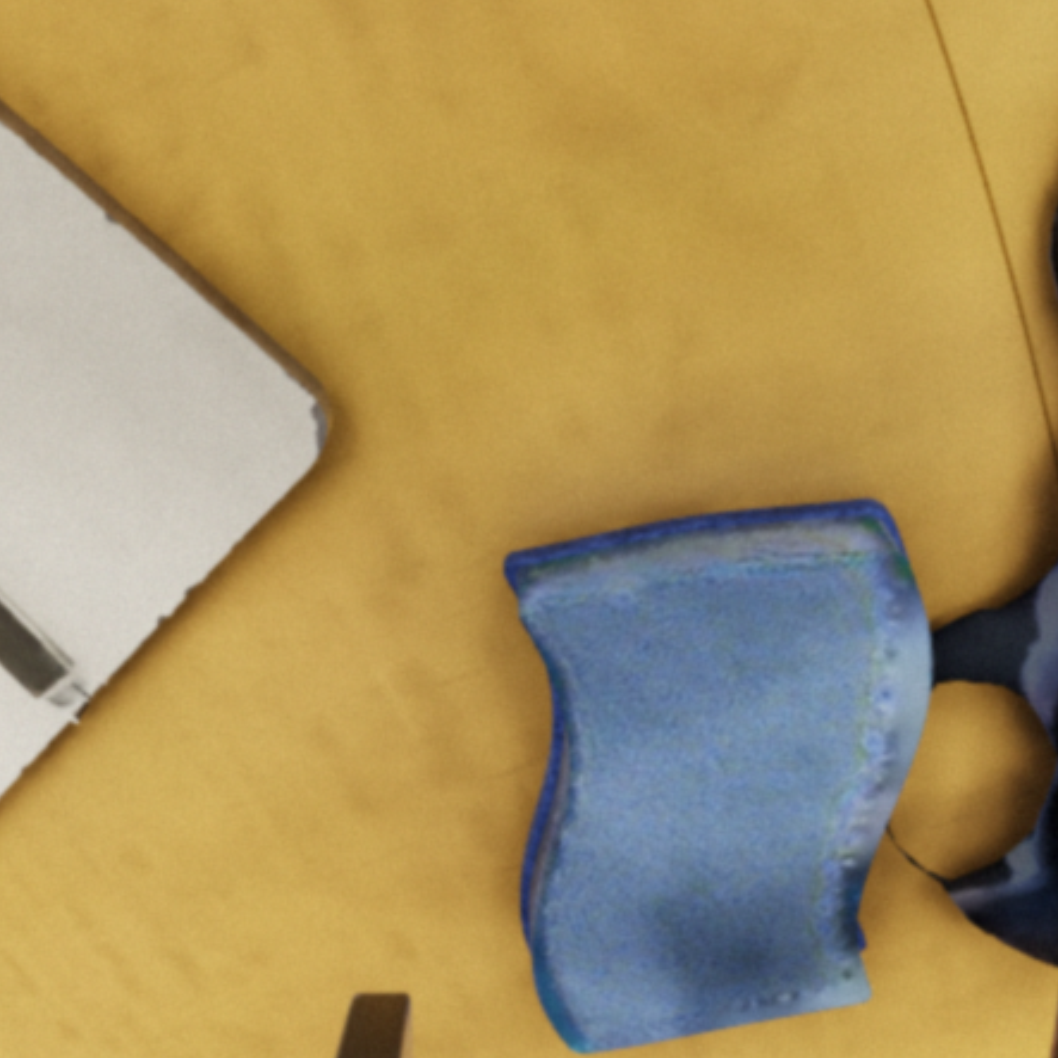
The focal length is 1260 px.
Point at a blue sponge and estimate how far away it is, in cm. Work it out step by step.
Location: (770, 817)
Opposite edges: (542, 784), (909, 767)
Size in the image = √((909 - 542)² + (784 - 767)²) = 367 px
Physical size ≈ 7.0 cm
Distance from the camera = focal length × physical size / size in the image = 1260 × 7.0 / 367 = 24.0 cm
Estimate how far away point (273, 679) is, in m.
0.24
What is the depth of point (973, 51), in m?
0.17
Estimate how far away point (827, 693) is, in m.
0.21
